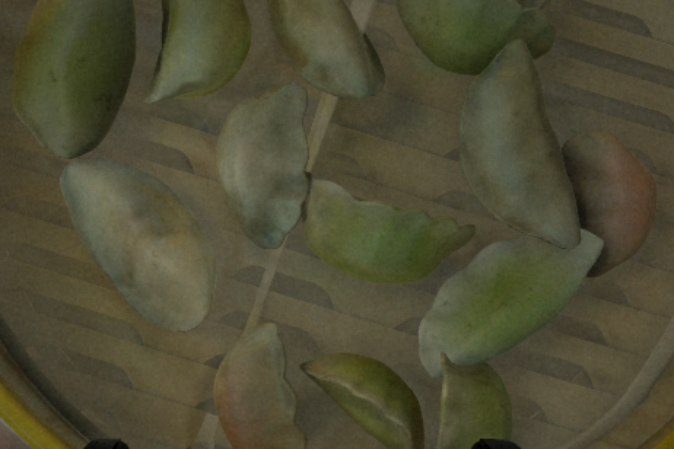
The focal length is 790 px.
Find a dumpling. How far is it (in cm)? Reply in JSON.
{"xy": [136, 207], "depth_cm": 22.0}
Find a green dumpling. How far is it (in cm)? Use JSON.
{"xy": [215, 44], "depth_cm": 21.7}
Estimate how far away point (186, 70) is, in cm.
21.6
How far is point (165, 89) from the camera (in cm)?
21.6
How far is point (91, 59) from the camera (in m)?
0.22
